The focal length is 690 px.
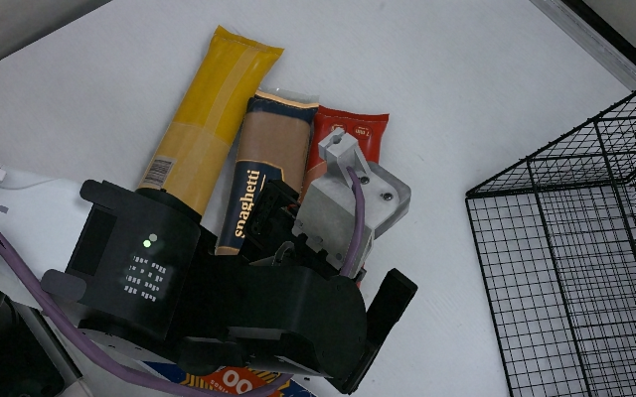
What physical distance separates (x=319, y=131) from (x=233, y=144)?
0.10 meters

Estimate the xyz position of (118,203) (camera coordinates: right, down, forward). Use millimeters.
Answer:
(-104, 3, 363)

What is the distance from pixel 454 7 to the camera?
0.89 m

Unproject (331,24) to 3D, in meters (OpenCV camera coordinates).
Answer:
(0.017, -0.219, 0.870)

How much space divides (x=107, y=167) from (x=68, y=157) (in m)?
0.05

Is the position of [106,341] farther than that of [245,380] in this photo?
No

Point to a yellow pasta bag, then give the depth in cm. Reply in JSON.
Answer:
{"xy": [203, 142], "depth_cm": 75.3}

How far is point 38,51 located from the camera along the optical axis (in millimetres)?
825

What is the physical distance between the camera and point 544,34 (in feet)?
2.91

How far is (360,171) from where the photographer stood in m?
0.47

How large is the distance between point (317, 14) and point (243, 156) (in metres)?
0.24

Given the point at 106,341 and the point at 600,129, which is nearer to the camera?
the point at 106,341

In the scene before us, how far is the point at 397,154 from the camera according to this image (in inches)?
31.48

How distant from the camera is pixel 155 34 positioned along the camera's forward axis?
33.32 inches

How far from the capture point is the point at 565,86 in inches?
33.64

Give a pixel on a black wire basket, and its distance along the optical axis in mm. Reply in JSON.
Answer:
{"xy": [610, 108], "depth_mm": 632}

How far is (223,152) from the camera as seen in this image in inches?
30.03

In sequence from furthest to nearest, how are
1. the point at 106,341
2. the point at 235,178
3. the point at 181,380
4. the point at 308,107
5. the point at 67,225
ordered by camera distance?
the point at 308,107, the point at 235,178, the point at 181,380, the point at 106,341, the point at 67,225

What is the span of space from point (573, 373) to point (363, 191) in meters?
0.39
